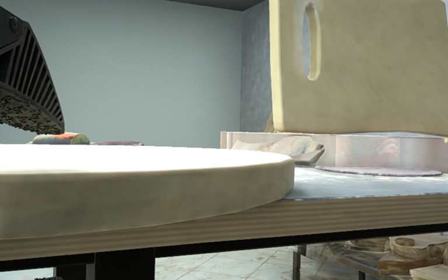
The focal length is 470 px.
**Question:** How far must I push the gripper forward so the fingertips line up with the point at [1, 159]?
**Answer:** Something like 2.0cm.

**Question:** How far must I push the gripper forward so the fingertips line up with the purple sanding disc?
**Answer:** Something like 30.9cm.

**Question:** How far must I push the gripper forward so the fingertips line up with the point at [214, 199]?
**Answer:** Something like 1.7cm.

